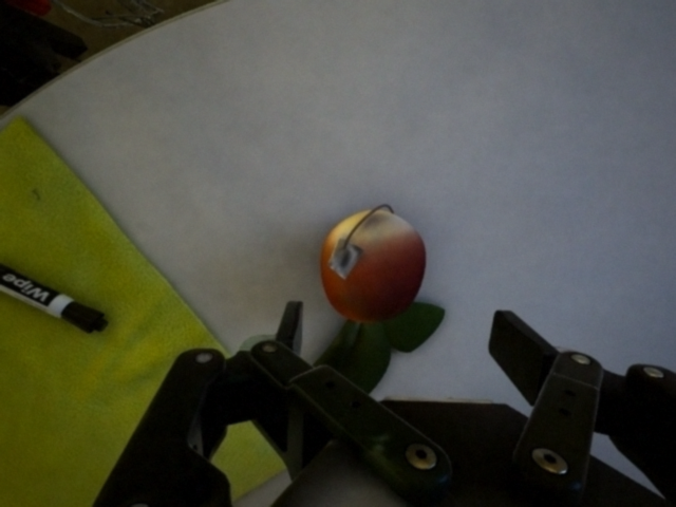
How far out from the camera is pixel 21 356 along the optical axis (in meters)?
0.30

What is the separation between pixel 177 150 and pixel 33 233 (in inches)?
5.28

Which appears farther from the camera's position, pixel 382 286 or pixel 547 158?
pixel 547 158

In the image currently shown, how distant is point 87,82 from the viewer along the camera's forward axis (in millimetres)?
252

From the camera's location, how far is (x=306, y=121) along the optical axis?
0.26 meters

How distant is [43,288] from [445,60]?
1.141 feet

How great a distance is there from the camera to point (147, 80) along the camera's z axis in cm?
25.2

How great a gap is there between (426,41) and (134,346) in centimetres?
33.1

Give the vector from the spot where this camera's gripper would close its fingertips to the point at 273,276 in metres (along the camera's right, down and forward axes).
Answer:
(-0.080, -0.009, 0.122)

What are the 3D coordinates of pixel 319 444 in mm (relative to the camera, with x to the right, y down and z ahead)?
(-5, 51, 95)

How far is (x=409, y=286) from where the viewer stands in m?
0.23

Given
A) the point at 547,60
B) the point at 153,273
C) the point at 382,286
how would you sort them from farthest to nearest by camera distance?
the point at 153,273, the point at 547,60, the point at 382,286

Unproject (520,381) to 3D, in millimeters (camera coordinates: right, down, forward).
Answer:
(68, 48, 133)

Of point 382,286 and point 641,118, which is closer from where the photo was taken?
point 382,286

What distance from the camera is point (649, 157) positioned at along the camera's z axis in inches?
10.63

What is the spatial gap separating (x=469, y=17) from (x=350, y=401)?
0.27m

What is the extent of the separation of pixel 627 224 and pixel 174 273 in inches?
14.47

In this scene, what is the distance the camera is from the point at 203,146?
0.867 ft

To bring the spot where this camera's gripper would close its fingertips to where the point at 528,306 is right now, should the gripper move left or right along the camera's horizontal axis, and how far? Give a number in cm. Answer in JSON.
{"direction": "right", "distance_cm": 13.6}

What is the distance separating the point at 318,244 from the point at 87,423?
269 millimetres

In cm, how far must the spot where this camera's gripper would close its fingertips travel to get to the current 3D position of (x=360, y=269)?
5.7

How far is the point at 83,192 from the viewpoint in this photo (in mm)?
269

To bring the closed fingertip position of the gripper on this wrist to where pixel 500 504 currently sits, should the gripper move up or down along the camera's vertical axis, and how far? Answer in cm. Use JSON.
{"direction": "down", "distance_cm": 1.8}

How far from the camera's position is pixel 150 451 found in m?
0.07

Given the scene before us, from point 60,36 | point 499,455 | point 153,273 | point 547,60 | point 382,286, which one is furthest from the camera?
point 60,36

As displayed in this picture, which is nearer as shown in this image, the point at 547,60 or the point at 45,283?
the point at 547,60

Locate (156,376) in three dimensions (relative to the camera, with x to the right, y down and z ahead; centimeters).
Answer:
(-15.8, 10.7, 30.9)
